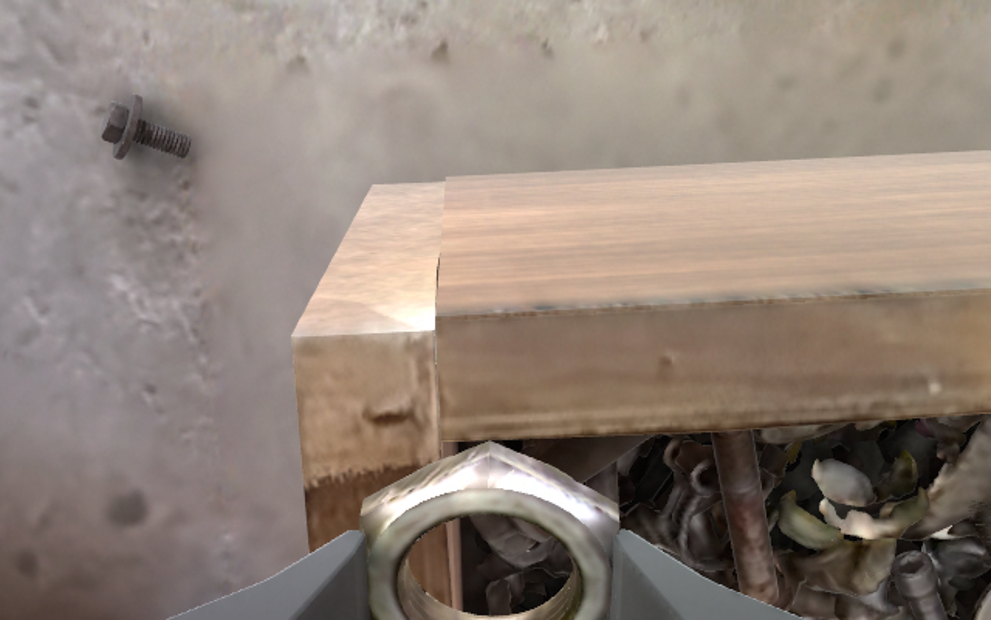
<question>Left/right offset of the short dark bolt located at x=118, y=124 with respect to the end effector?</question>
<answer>Roughly 11.6 cm to the left for the short dark bolt located at x=118, y=124.</answer>
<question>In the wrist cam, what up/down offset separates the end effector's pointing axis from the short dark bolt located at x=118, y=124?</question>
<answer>Roughly 1.8 cm up.</answer>
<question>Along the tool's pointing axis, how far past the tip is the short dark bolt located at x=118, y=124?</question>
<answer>It's 22.1 cm.</answer>
